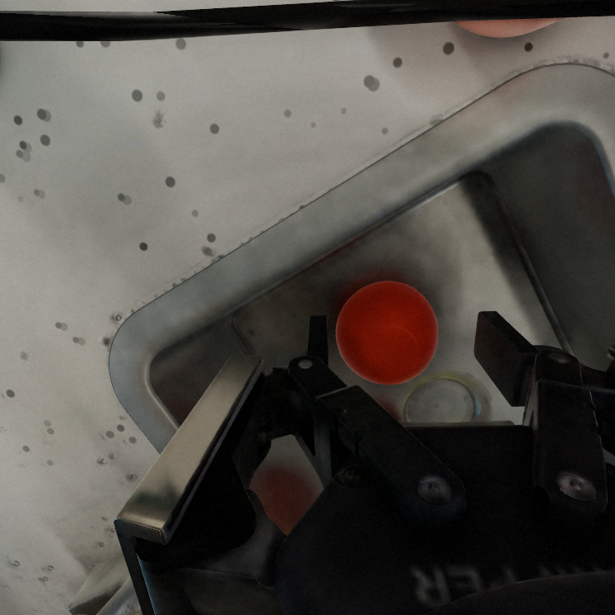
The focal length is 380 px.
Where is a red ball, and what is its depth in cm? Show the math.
Location: (396, 329)
Edges: (386, 280), (386, 384)
Size in pixels = 384 - 280 = 104 px
Physical size ≈ 4.5 cm
Distance = focal length × physical size / size in pixels = 380 × 4.5 / 104 = 16.4 cm
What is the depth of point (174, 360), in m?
0.150
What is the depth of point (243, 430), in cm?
9.7
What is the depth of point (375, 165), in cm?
11.2
